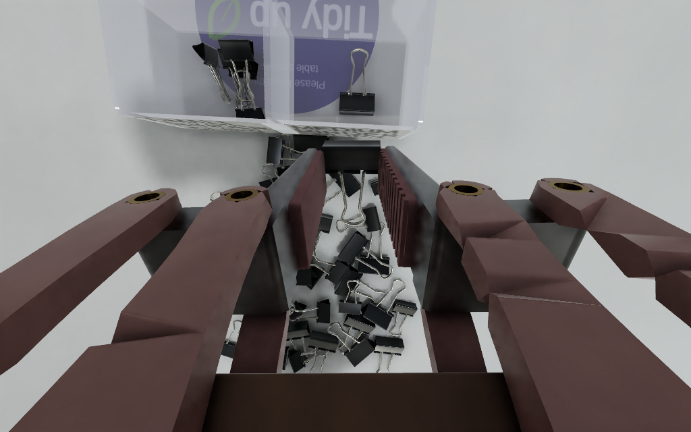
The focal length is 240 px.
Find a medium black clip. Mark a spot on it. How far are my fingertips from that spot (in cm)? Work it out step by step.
Where the fingertips would meet: at (351, 171), depth ≈ 10.8 cm
Medium black clip: at (346, 160), depth ≈ 10.6 cm
Ahead = object depth − fingertip depth = 10.6 − 10.8 = -0.2 cm
Right of the fingertips ≈ -0.2 cm
Down from the fingertips ≈ -0.5 cm
Total distance = √(ahead² + right² + down²) = √((-0.2)² + (-0.2)² + (-0.5)²) = 0.6 cm
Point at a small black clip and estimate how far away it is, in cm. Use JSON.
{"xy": [399, 308], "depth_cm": 20.7}
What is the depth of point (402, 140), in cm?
18.5
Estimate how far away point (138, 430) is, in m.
0.01
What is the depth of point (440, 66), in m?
0.17
